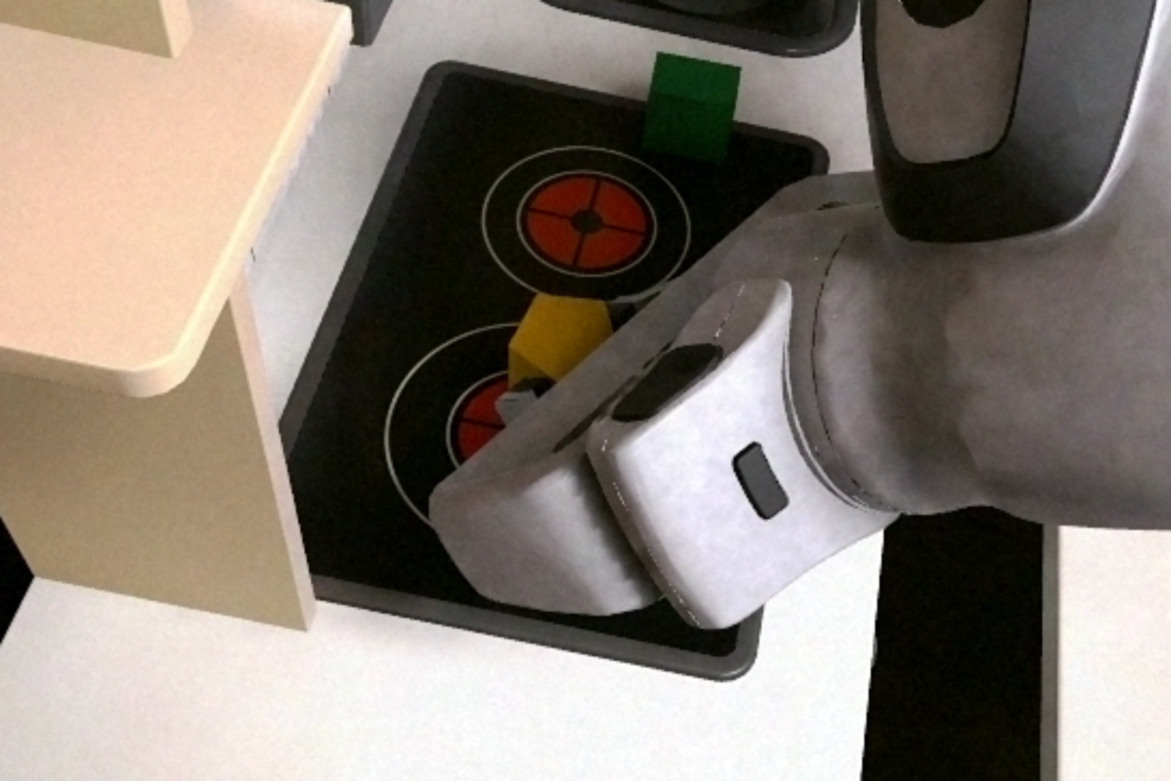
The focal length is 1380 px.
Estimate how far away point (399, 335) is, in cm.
55.4
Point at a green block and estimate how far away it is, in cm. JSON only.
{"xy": [678, 95], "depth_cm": 60.4}
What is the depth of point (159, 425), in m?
0.380
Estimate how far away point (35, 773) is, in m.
0.439
